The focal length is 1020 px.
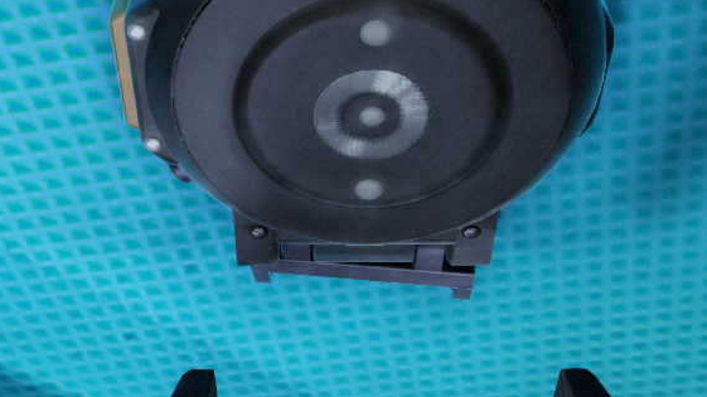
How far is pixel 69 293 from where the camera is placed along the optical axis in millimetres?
138

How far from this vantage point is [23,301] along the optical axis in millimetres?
139

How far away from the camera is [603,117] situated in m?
0.118

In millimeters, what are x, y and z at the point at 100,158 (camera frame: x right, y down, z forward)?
(-30, -5, 121)

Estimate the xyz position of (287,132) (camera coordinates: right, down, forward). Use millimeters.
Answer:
(-6, -6, 99)

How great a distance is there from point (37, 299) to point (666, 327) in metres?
0.087

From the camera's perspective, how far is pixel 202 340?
0.145 meters

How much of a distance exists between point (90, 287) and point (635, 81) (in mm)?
75

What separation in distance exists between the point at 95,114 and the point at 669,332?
85 mm

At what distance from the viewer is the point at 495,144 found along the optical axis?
10.2 cm

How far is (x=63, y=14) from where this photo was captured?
4.18 inches

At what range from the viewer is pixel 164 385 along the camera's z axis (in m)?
0.153

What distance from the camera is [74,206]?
0.126 m

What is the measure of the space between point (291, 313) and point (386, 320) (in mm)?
13

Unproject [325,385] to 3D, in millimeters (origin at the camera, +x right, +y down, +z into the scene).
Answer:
(-4, 28, 153)

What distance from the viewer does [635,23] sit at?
10.9 cm
